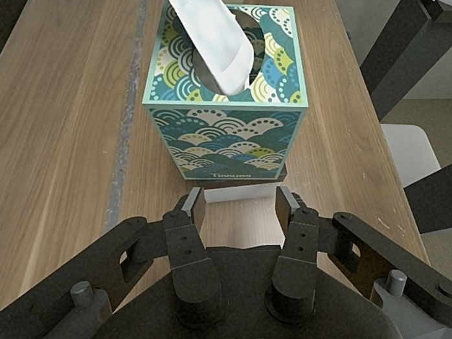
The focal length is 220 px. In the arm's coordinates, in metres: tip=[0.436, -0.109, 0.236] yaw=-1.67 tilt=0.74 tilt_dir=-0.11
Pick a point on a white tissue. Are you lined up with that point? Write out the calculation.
White tissue: at (221, 42)
Where the gripper would land, going straight down: (238, 237)
Offset right in the picture ≈ -0.013 m
Offset up in the picture ≈ 0.096 m
Picture right, in the arm's axes = (cos(yaw), sin(yaw)) = (cos(-1.67), sin(-1.67)) = (-0.099, -0.995)
Picture up, in the arm's axes = (-sin(yaw), cos(yaw)) = (0.995, -0.099)
Move = offset right × picture right + offset up × picture up = -0.013 × (-0.099, -0.995) + 0.096 × (0.995, -0.099) = (0.097, 0.003) m
Target = tip + move = (0.436, -0.109) + (0.097, 0.003) = (0.533, -0.106) m
Length of the move = √(0.097² + 0.003²) = 0.097 m
Lined up (within 0.02 m)? 0.097 ≥ 0.02, so no
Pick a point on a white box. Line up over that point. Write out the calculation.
White box: at (257, 192)
Where the gripper would land, going straight down: (238, 237)
Offset right in the picture ≈ 0.029 m
Offset up in the picture ≈ 0.062 m
Picture right, in the arm's axes = (cos(yaw), sin(yaw)) = (cos(-1.67), sin(-1.67)) = (-0.099, -0.995)
Picture up, in the arm's axes = (-sin(yaw), cos(yaw)) = (0.995, -0.099)
Move = offset right × picture right + offset up × picture up = 0.029 × (-0.099, -0.995) + 0.062 × (0.995, -0.099) = (0.059, -0.035) m
Target = tip + move = (0.436, -0.109) + (0.059, -0.035) = (0.495, -0.144) m
Length of the move = √(0.059² + (-0.035)²) = 0.069 m
Already lined up (within 0.02 m)? 0.069 ≥ 0.02, so no
